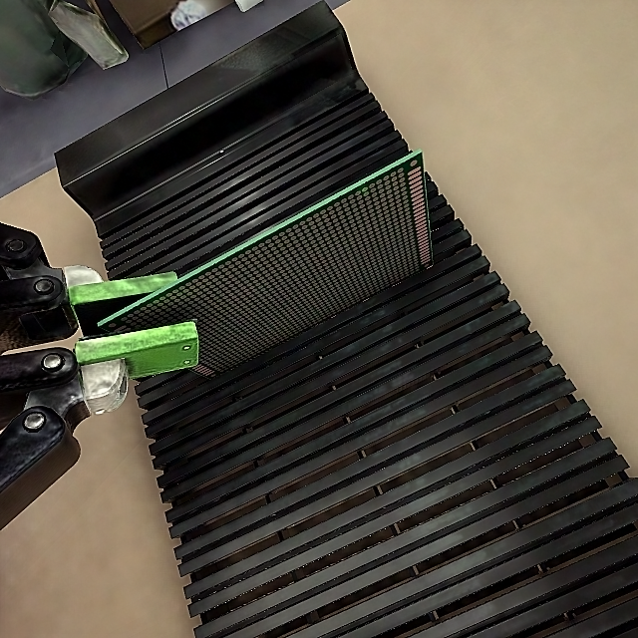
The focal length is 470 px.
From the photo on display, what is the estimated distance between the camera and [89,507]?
0.813ft

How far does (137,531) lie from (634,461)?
0.231 meters

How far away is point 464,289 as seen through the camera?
8.18 inches

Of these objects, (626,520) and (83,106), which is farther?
(83,106)

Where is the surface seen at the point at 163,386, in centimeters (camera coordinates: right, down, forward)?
(-7.6, 3.3, 23.0)

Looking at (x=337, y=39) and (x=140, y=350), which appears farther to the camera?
(x=337, y=39)

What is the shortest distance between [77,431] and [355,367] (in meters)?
0.169

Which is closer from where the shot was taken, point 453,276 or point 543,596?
point 543,596

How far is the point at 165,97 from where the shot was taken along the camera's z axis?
0.265 m

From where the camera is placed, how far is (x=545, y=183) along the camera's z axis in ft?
0.801

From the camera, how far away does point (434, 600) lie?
171mm

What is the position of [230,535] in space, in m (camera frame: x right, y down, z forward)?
(-0.038, 0.093, 0.200)

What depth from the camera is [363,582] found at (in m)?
0.179

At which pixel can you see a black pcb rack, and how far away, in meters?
[422, 604], 0.171 meters

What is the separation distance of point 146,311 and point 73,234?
0.199 meters

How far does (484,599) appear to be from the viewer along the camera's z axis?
0.171 m

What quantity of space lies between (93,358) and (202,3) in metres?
1.991

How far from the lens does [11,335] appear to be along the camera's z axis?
0.160 m
